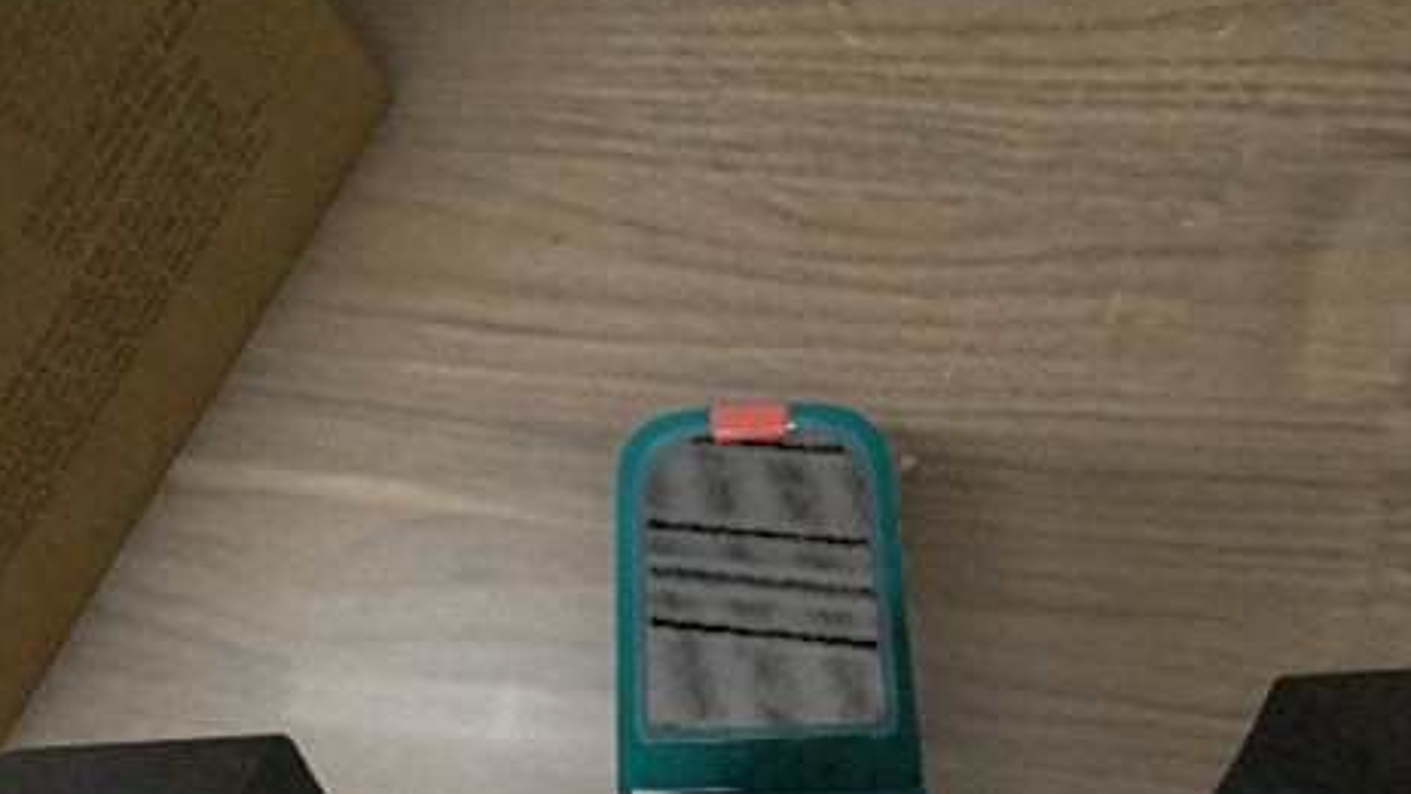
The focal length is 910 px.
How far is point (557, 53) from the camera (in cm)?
24.9
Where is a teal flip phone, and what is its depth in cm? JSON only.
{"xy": [722, 685], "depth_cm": 15.2}
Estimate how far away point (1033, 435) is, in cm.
22.7
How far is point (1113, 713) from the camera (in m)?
0.22
